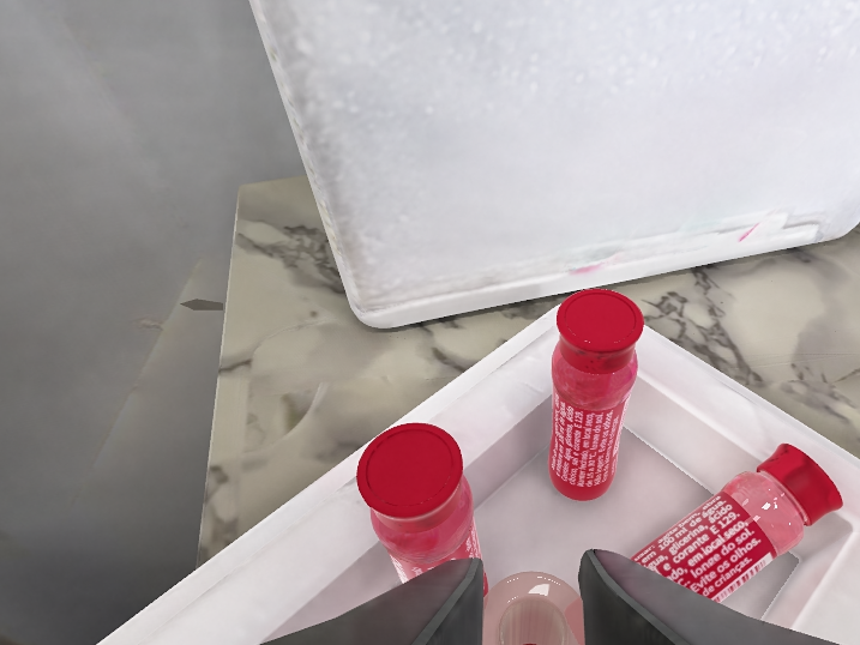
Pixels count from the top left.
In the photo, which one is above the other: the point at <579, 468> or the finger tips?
The point at <579, 468>.

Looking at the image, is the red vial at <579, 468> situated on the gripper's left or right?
Right.

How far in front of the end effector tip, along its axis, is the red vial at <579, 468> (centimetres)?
7.0 cm.

